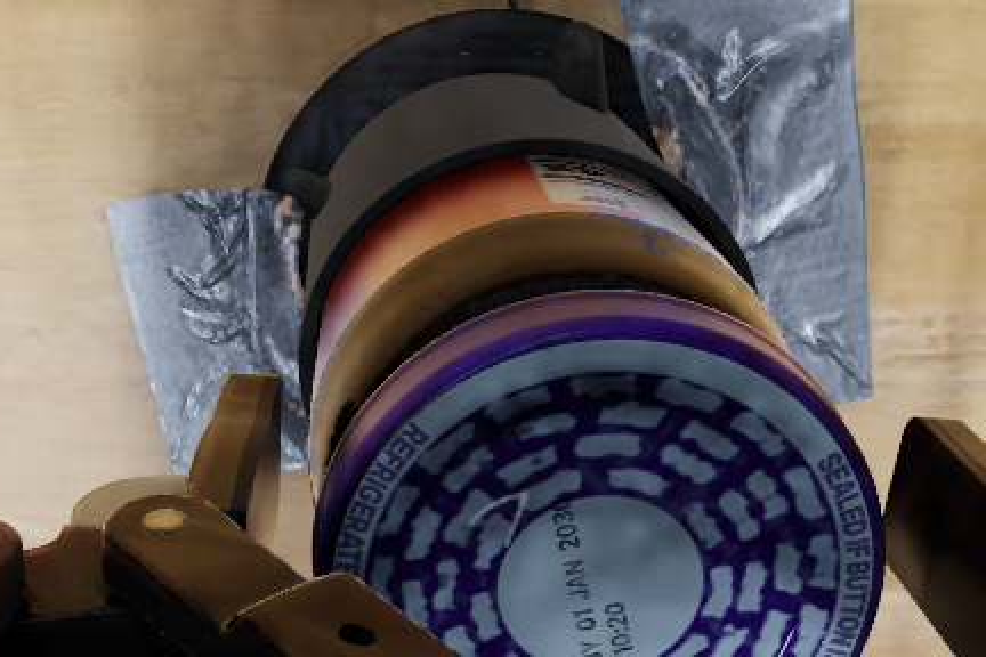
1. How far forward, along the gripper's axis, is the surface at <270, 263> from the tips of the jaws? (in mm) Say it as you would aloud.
Eighty-six millimetres
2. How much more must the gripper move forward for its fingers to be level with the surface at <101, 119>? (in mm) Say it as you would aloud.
Ninety-two millimetres
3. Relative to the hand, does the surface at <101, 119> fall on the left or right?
Left
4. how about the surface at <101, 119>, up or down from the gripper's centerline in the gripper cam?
Up
